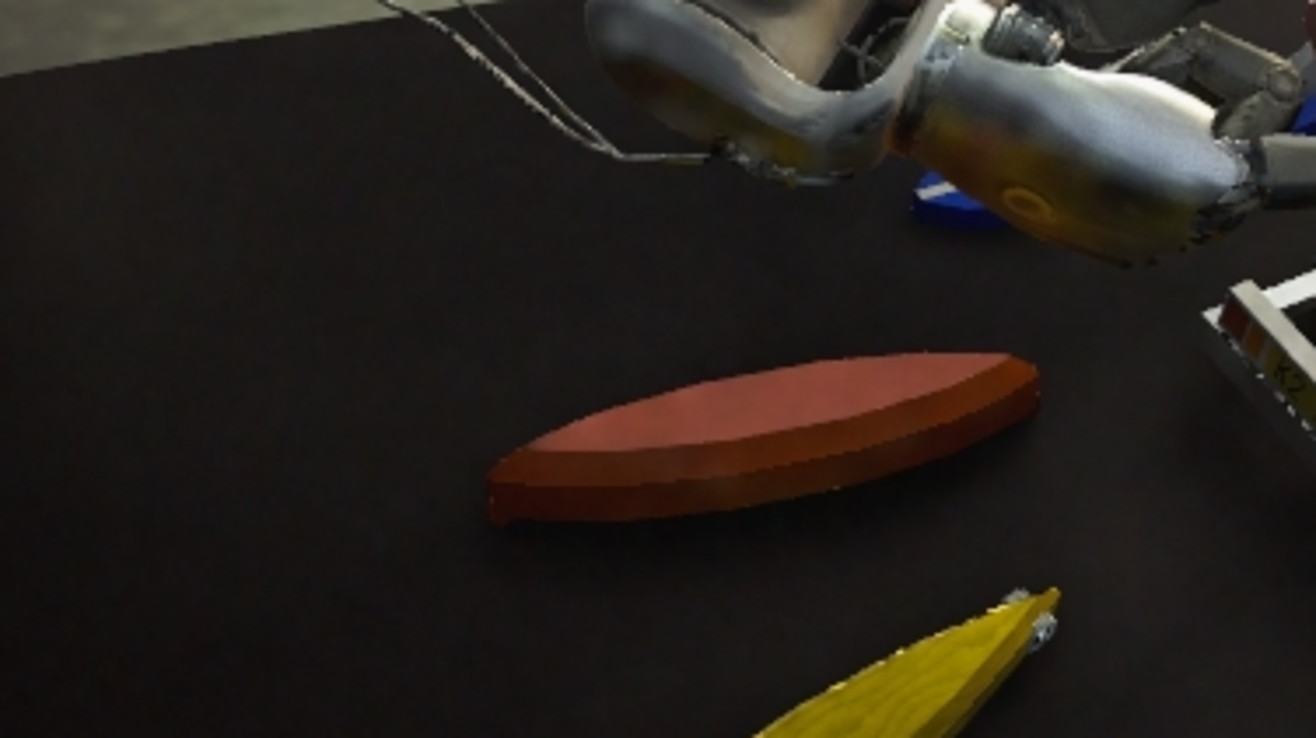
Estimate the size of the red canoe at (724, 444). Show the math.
Real size: about 22.8 cm
Edge pixels: (487, 488), (1038, 387)
Size in pixels = sqrt((1038 - 487)^2 + (488 - 387)^2) = 560 px
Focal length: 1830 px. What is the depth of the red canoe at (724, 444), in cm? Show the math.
Distance = focal length * real size / size in pixels = 1830 * 22.8 / 560 = 74.5 cm
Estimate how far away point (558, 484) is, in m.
0.693
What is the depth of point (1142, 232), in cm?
58.2
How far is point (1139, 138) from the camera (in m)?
0.559
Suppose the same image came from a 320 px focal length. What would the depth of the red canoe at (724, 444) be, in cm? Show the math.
Distance = focal length * real size / size in pixels = 320 * 22.8 / 560 = 13.0 cm
